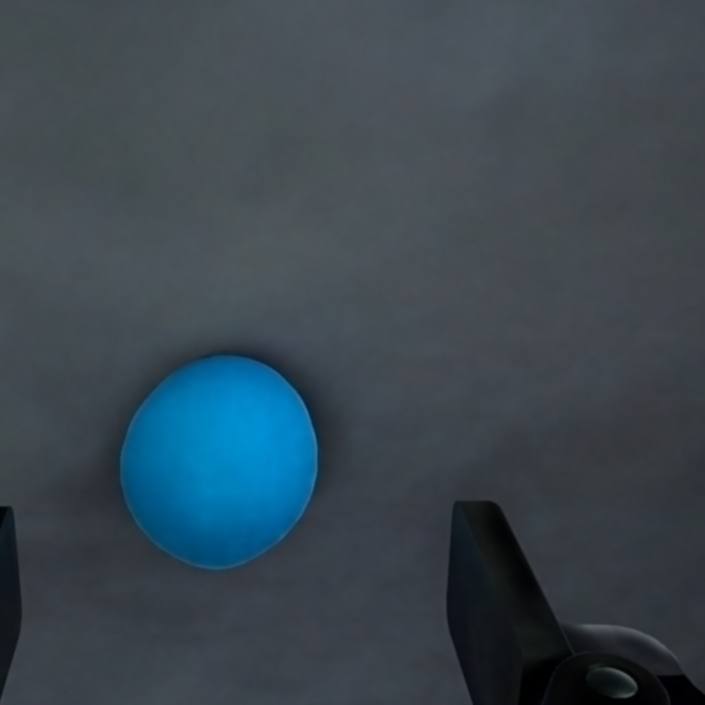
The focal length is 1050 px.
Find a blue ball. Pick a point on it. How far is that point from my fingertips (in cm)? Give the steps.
Where the fingertips would meet: pixel (233, 539), depth ≈ 16.1 cm
Blue ball: pixel (238, 449), depth ≈ 15.9 cm
Ahead = object depth - fingertip depth = 15.9 - 16.1 = -0.2 cm
Right of the fingertips ≈ 0.1 cm
Down from the fingertips ≈ -1.4 cm
Distance = √(ahead² + right² + down²) = √((-0.2)² + 0.1² + (-1.4)²) = 1.4 cm
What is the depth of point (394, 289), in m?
0.171
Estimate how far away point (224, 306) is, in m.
0.173
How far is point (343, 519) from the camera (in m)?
0.205
